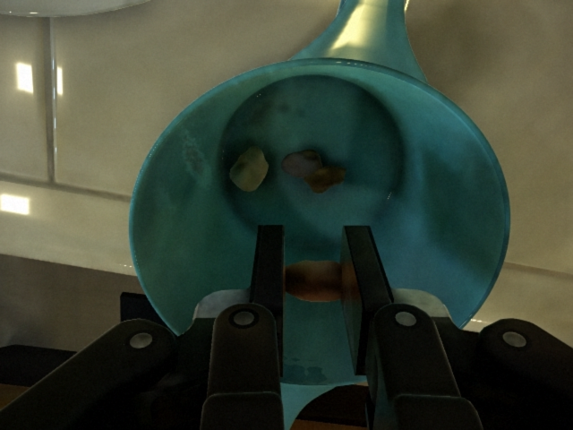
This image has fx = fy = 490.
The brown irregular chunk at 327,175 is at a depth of 17.2 cm.
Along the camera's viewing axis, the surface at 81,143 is 18.0 cm out.
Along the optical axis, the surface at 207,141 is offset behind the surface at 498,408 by 6.6 cm.
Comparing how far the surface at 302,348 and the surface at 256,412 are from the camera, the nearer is the surface at 256,412.
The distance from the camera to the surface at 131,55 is 16.5 cm.
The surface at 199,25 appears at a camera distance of 16.1 cm.
